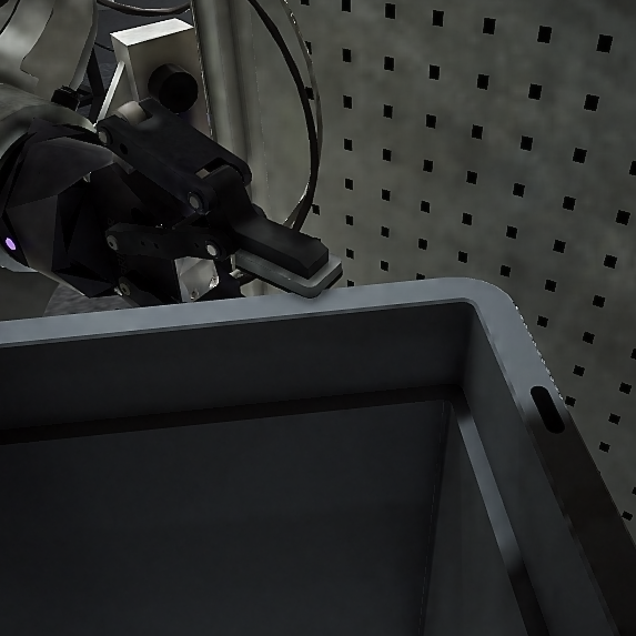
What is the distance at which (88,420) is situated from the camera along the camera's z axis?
26.1 centimetres

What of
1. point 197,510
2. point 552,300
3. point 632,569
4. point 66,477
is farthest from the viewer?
point 552,300

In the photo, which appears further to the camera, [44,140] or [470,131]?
[470,131]

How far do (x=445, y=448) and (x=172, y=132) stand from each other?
0.17 m

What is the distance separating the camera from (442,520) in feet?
1.00

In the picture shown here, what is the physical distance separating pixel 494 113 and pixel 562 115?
48 millimetres

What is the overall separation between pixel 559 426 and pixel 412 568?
0.592 ft

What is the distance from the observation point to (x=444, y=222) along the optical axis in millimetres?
578

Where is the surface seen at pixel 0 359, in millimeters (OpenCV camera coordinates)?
(-111, 14, 237)

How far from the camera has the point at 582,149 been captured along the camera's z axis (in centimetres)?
47.5

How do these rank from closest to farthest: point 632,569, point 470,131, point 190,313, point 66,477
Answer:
1. point 632,569
2. point 190,313
3. point 66,477
4. point 470,131

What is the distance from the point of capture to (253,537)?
0.32 metres

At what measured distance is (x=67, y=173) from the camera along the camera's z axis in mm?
293

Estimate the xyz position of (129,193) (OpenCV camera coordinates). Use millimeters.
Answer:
(-78, -51, 282)

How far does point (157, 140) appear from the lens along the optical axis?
0.26m

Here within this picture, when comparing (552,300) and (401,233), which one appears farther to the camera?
(401,233)

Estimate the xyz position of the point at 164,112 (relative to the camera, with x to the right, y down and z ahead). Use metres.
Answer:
(-0.060, -0.080, 0.267)

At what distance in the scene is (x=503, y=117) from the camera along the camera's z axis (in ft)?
1.62

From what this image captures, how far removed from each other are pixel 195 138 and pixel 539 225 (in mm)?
343

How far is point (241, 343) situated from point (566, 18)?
329 mm

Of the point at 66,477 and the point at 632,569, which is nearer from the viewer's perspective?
the point at 632,569

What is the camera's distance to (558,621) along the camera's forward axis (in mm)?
185

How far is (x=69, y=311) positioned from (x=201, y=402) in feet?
5.83
